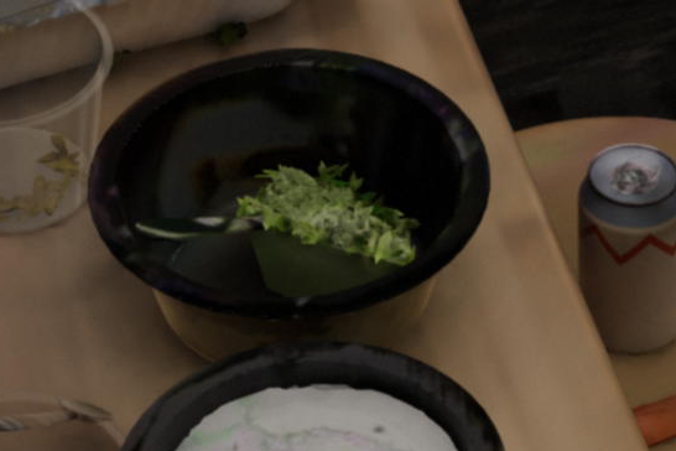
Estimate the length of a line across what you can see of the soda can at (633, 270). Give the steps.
True size ≈ 13.1 cm
Endpoints: (633, 143), (633, 353)
Apparent size = 353 - 143 = 210 px
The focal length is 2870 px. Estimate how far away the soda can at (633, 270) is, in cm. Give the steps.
Distance from the camera = focal length * true size / apparent size = 2870 * 13.1 / 210 = 179.0 cm
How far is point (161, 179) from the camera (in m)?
1.366
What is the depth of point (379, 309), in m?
1.299
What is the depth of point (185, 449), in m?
1.225
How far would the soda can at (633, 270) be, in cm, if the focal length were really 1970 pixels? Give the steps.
Distance from the camera = focal length * true size / apparent size = 1970 * 13.1 / 210 = 122.9 cm
